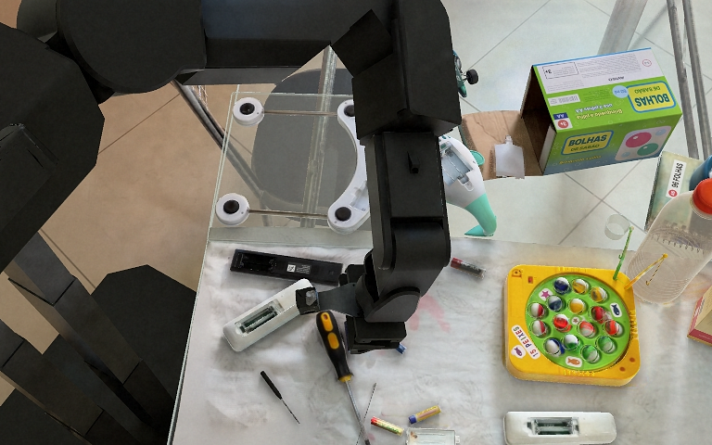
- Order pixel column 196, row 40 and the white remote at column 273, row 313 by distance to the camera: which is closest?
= pixel column 196, row 40
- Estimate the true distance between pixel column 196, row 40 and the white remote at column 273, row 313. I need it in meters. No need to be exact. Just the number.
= 0.49
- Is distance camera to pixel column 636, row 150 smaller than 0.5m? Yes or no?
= no
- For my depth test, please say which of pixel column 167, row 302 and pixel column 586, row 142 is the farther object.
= pixel column 167, row 302
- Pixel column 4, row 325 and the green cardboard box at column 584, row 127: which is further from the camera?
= green cardboard box at column 584, row 127
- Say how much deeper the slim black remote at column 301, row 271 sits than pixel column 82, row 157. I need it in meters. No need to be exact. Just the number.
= 0.45
